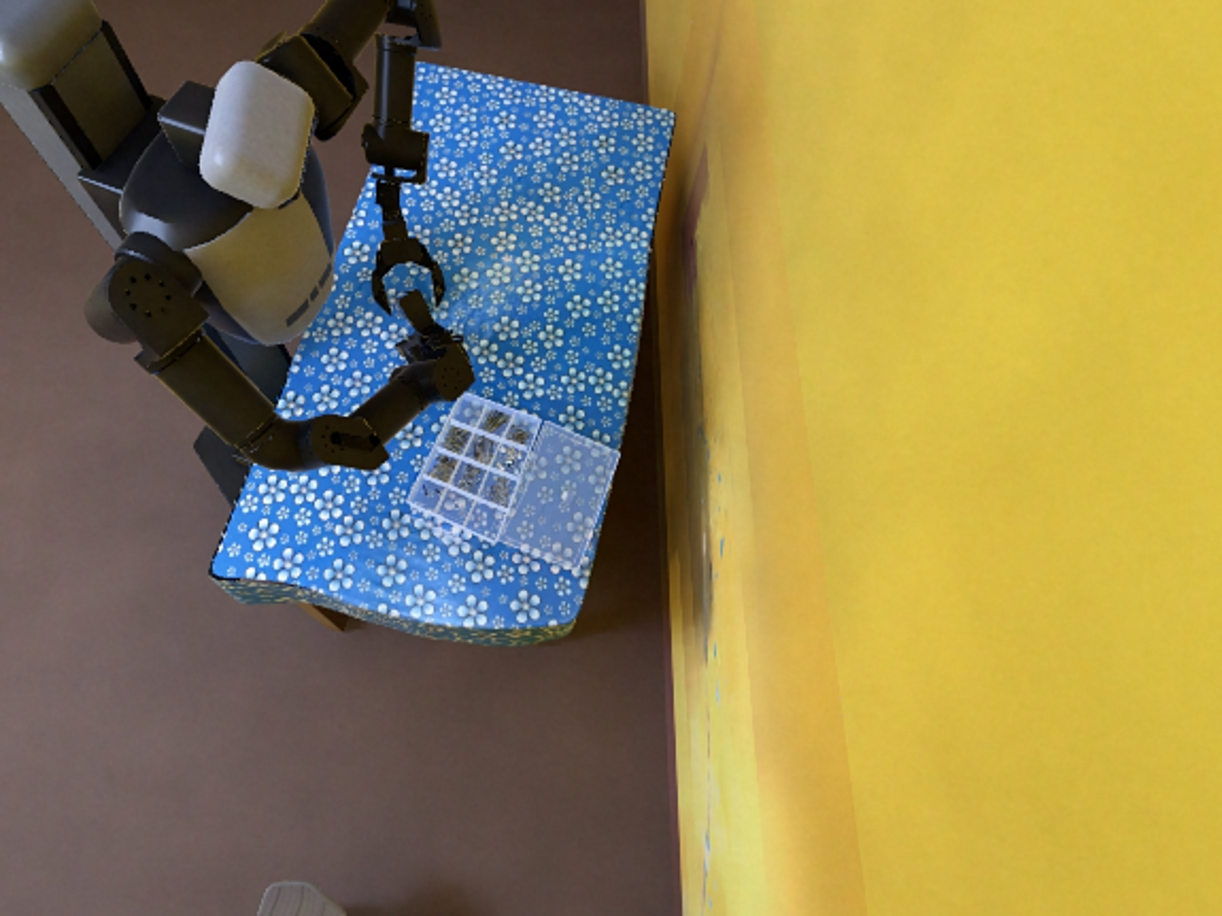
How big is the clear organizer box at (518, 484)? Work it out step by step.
Physical span ~ 36.8 cm
Edge pixels: (429, 452), (599, 513)
Apparent span = sqrt((599 - 429)**2 + (513 - 452)**2) = 181 px
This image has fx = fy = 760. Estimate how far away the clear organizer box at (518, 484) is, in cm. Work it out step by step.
Distance = focal length * physical span / apparent span = 760 * 36.8 / 181 = 154.5 cm
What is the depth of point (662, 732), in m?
2.058
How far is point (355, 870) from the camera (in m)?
1.882
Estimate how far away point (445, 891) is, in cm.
187.6
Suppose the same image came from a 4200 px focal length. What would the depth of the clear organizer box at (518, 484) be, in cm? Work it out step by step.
Distance = focal length * physical span / apparent span = 4200 * 36.8 / 181 = 853.9 cm
